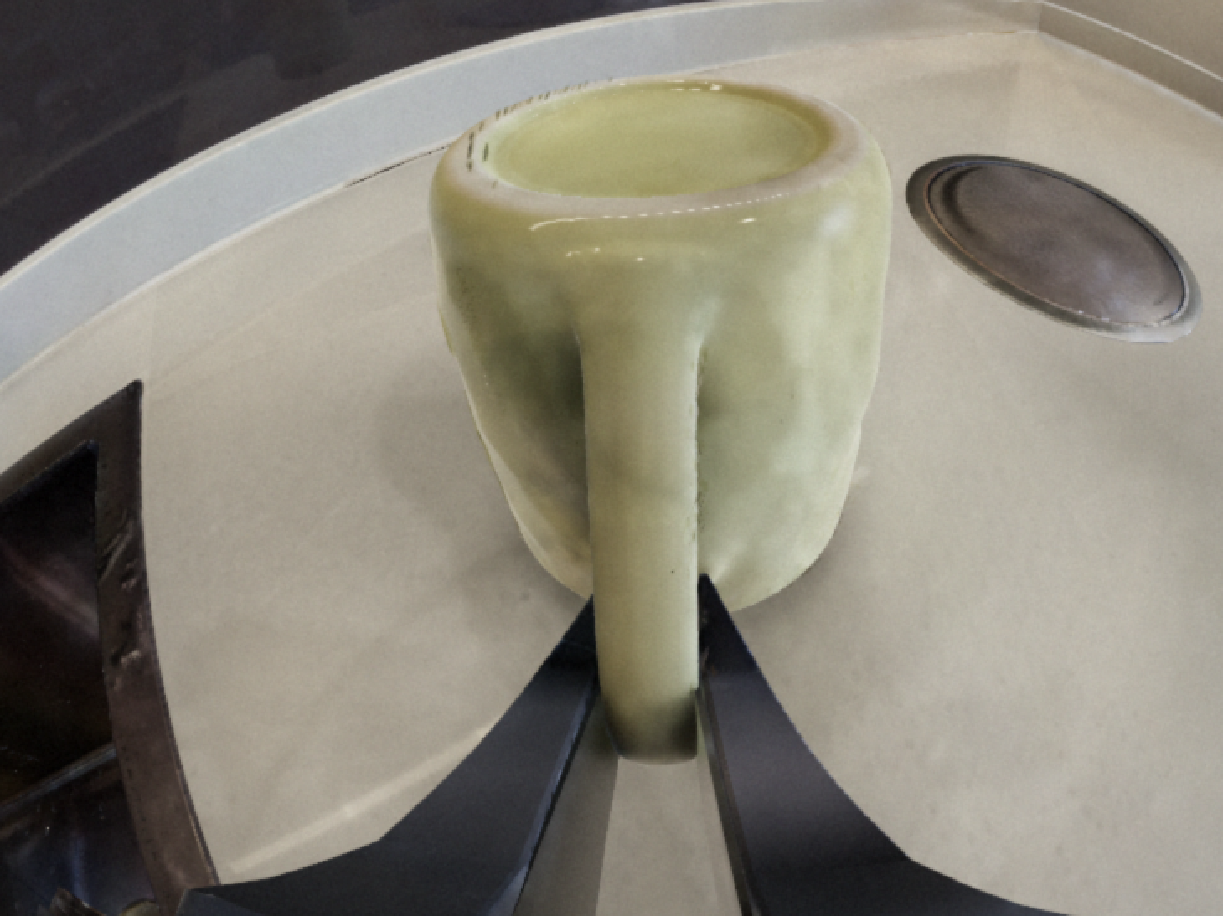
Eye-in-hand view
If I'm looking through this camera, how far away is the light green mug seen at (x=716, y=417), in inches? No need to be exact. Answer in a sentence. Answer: The light green mug seen at (x=716, y=417) sits 3 inches from the camera.
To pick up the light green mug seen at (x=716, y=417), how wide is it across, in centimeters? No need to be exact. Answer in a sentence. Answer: The real-world width of the light green mug seen at (x=716, y=417) is close to 7 centimeters.
